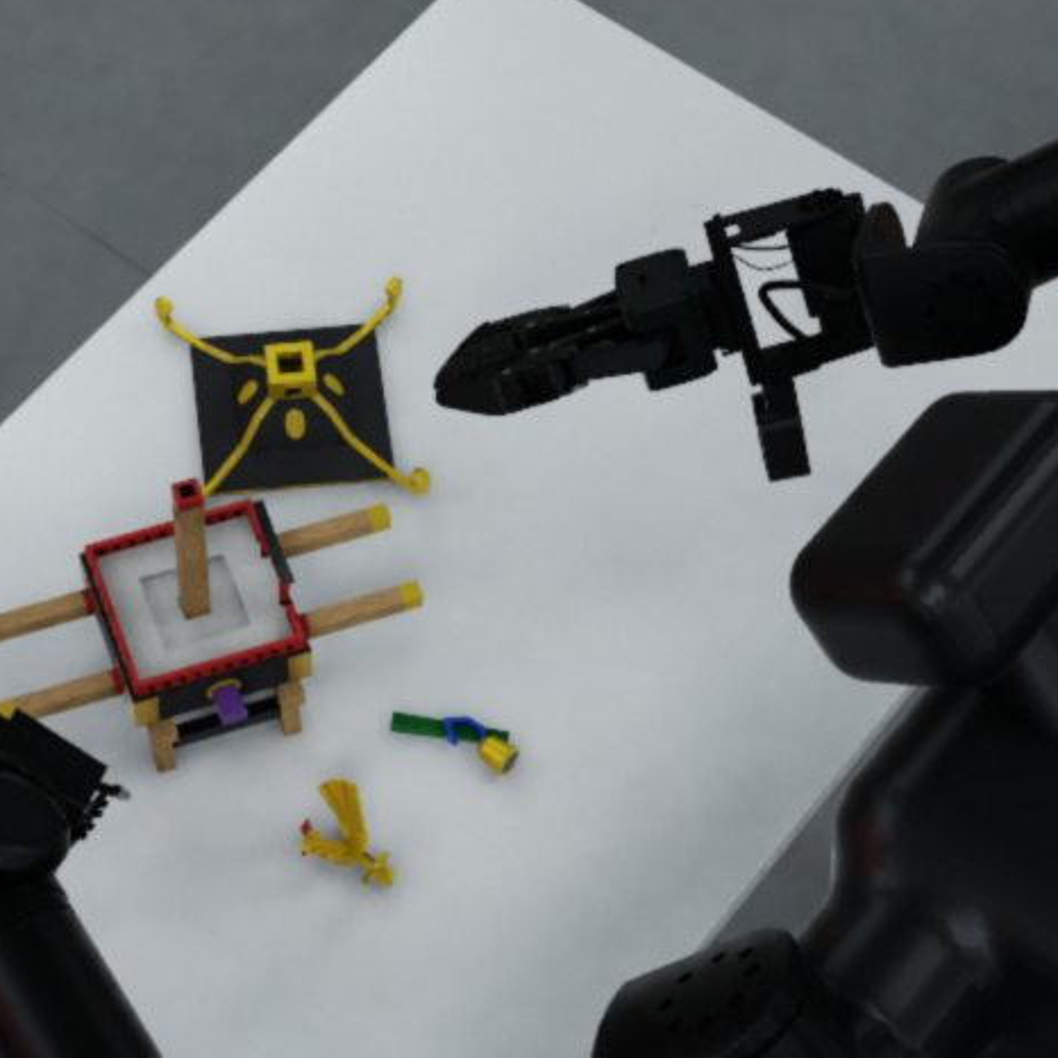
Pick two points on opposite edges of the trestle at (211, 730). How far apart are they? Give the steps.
Real span ≈ 9.9 cm
Edge pixels: (152, 748), (301, 705)
Span in the image = √((301 − 152)² + (748 − 705)²) = 155 px
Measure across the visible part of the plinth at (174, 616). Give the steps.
Real span ≈ 12.5 cm
Edge pixels: (104, 638), (292, 582)
Span in the image = √((292 − 104)² + (638 − 582)²) = 196 px
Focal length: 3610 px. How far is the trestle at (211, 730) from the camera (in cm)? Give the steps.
Distance from the camera = focal length × real span / span in the image = 3610 × 9.9 / 155 = 230.6 cm
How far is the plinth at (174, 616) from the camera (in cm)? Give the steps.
Distance from the camera = focal length × real span / span in the image = 3610 × 12.5 / 196 = 230.2 cm
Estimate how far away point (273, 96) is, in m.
3.636
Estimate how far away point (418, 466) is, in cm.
244.0
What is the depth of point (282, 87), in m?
3.643
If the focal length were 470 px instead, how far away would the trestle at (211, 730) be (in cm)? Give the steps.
Distance from the camera = focal length × real span / span in the image = 470 × 9.9 / 155 = 30.0 cm
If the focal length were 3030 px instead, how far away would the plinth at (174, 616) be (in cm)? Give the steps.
Distance from the camera = focal length × real span / span in the image = 3030 × 12.5 / 196 = 193.2 cm
